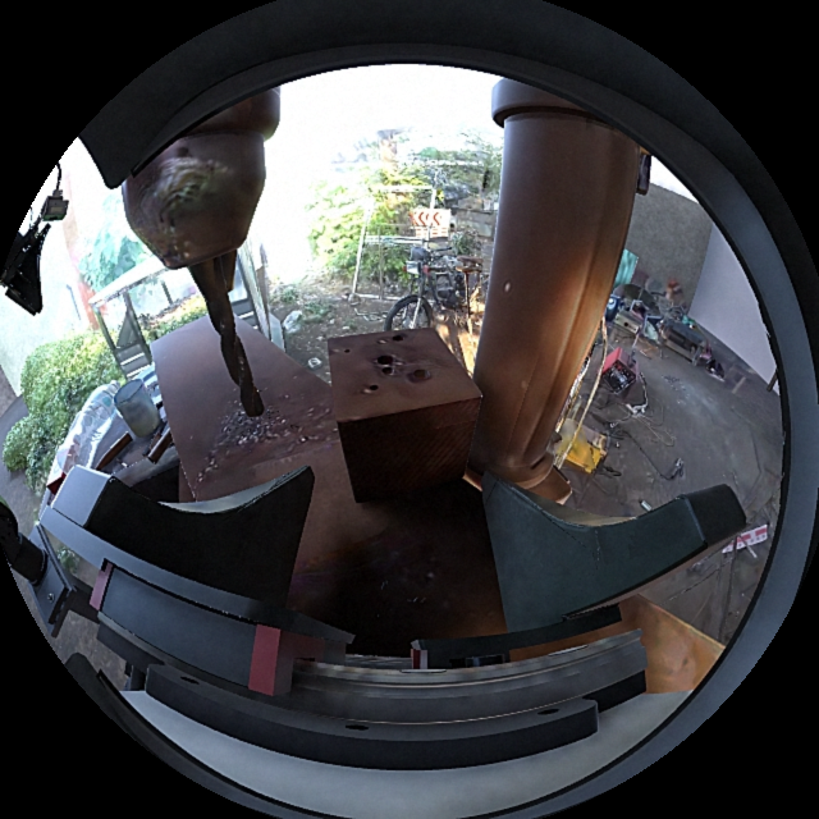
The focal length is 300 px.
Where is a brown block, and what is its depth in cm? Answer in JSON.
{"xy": [393, 401], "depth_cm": 12.5}
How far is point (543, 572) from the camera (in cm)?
7.5
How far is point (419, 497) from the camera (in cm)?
15.7
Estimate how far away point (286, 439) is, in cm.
18.5
